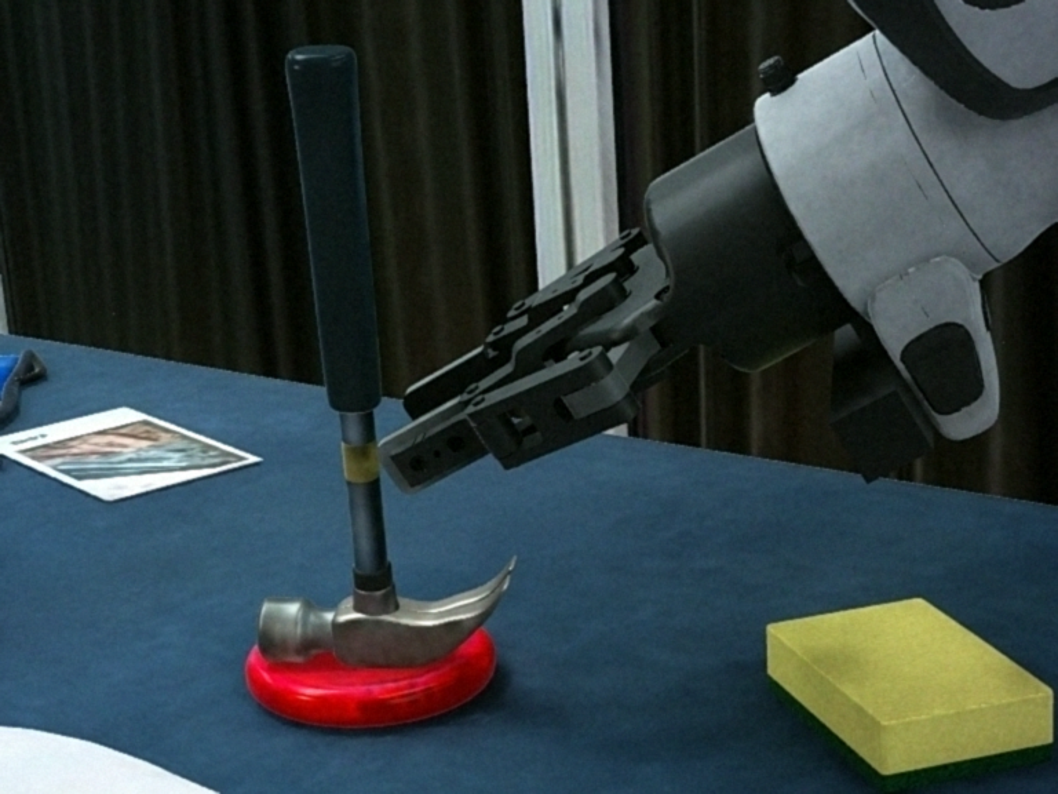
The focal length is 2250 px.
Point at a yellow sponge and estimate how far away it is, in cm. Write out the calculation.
Location: (876, 713)
Opposite edges: (796, 714), (1028, 673)
Apparent span = √((1028 - 796)² + (714 - 673)²) = 236 px
Actual span ≈ 8.6 cm
Distance from the camera = focal length · actual span / apparent span = 2250 · 8.6 / 236 = 82.0 cm
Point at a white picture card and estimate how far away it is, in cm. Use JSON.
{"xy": [99, 456], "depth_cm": 116.8}
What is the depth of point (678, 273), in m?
0.742
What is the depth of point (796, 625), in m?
0.841
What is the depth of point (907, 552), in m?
0.988
